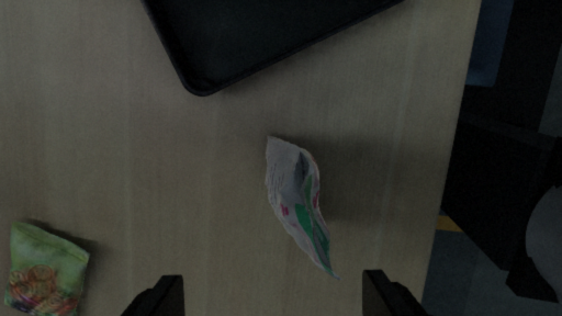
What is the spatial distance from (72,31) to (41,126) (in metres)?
0.109

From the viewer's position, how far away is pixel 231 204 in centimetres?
41.0

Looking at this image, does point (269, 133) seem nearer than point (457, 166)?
Yes

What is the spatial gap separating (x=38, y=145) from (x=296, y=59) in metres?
0.295

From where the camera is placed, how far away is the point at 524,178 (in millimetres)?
400

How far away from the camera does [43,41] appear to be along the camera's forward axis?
378 millimetres

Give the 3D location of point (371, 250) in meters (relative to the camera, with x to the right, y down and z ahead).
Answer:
(0.101, 0.104, 0.414)

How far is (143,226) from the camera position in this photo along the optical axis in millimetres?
423

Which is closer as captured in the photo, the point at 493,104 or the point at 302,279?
the point at 302,279

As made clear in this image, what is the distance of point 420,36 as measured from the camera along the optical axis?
0.357 meters

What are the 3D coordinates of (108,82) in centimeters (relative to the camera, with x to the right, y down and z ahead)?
(-17.9, -7.8, 38.5)

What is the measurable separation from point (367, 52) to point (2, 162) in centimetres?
41.2

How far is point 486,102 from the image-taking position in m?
1.006

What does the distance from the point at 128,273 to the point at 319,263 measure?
0.269 metres

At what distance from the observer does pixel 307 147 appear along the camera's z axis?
39.0 centimetres

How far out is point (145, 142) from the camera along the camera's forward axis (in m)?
0.398

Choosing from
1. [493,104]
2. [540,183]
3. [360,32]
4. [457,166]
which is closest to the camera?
[360,32]
